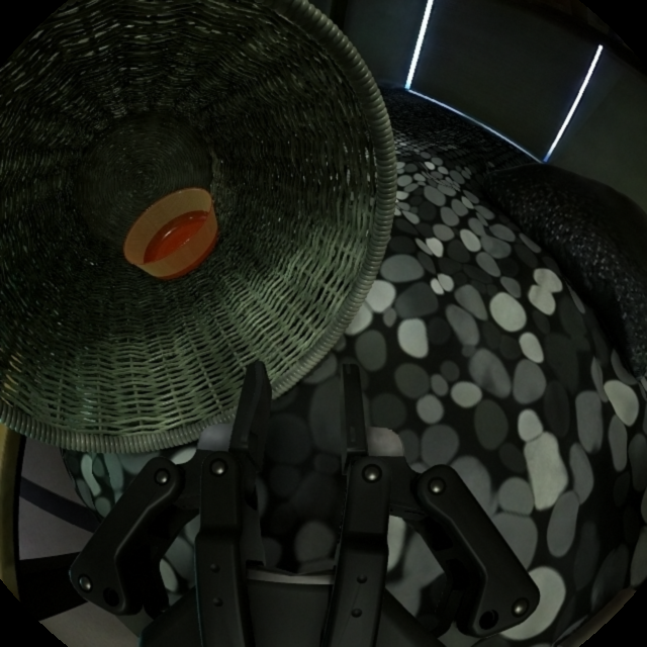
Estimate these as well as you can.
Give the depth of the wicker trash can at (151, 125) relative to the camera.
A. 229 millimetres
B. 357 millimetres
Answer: A
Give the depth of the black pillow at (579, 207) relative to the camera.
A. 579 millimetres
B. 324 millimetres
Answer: B
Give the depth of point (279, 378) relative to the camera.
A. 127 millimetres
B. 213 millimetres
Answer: B
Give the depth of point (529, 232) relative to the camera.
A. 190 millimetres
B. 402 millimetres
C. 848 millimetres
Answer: B
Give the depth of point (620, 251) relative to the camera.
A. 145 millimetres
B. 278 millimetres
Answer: B
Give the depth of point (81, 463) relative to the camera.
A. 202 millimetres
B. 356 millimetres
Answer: A
